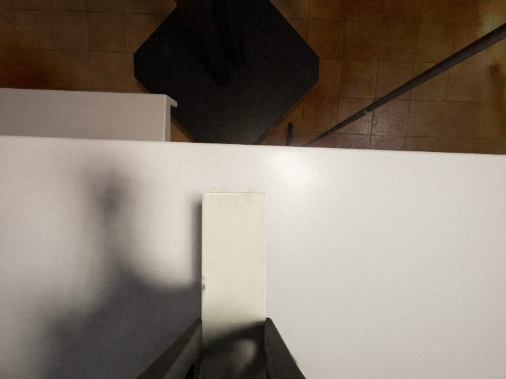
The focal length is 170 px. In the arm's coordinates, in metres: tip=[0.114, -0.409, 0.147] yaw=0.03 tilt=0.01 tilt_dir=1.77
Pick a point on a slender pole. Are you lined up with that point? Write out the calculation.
Slender pole: pixel (435, 70)
Going straight down, the gripper lands at: (242, 261)
Gap right in the picture ≈ 0.183 m
Gap up in the picture ≈ 0.172 m
Picture right, in the arm's axes = (cos(yaw), sin(yaw)) = (cos(0.03), sin(0.03)) = (1.000, 0.030)
Picture up, in the arm's axes = (-sin(yaw), cos(yaw)) = (-0.030, 1.000)
Move = gap right × picture right + gap up × picture up = 0.183 × (1.000, 0.030) + 0.172 × (-0.030, 1.000) = (0.178, 0.177) m
New position = tip + move = (0.114, -0.409) + (0.178, 0.177) = (0.292, -0.232) m
Distance to move = √(0.178² + 0.177²) = 0.251 m
Lined up (within 0.02 m)? 0.251 ≥ 0.02, so no
